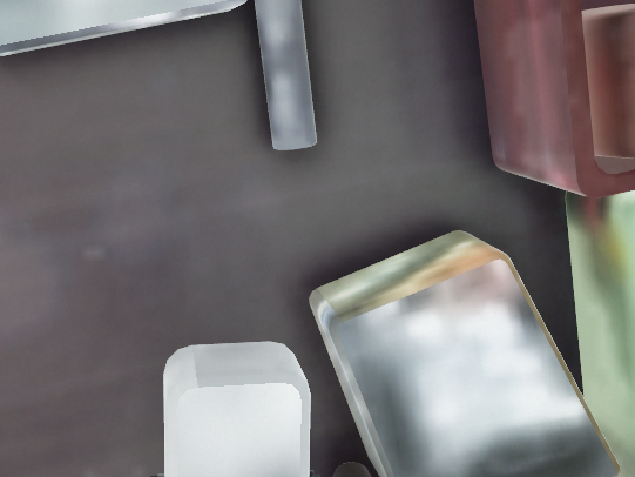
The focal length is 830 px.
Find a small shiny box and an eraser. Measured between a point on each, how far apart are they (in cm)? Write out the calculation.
Small shiny box: pixel (517, 417), depth ≈ 17.8 cm
Eraser: pixel (232, 435), depth ≈ 10.7 cm
Gap across the image ≈ 6.0 cm
Depth gap = 17.8 - 10.7 = 7.1 cm
Distance = √(gap across the image² + depth gap²) = √(6.0² + 7.1²) = 9.3 cm
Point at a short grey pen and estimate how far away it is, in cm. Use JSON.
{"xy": [279, 21], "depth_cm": 17.4}
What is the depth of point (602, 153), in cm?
16.5
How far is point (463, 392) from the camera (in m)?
0.177
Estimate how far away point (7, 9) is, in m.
0.158
